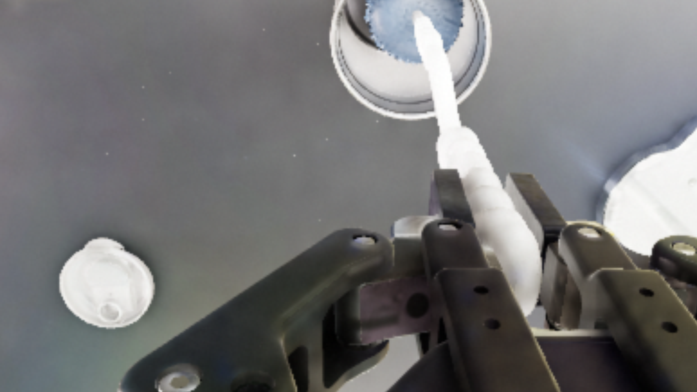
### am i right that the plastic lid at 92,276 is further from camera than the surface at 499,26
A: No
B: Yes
B

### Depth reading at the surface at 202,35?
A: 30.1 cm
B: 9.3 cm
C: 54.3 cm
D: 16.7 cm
C

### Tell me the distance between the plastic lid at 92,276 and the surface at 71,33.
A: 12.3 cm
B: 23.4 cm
B

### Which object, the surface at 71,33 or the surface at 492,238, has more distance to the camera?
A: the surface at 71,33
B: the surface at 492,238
A

